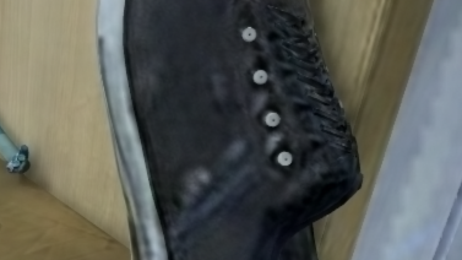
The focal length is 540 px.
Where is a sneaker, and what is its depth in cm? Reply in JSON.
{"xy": [204, 160], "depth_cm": 20.0}
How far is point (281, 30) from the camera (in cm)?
20.4
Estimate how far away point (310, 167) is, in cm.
19.8
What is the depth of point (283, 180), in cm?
19.8
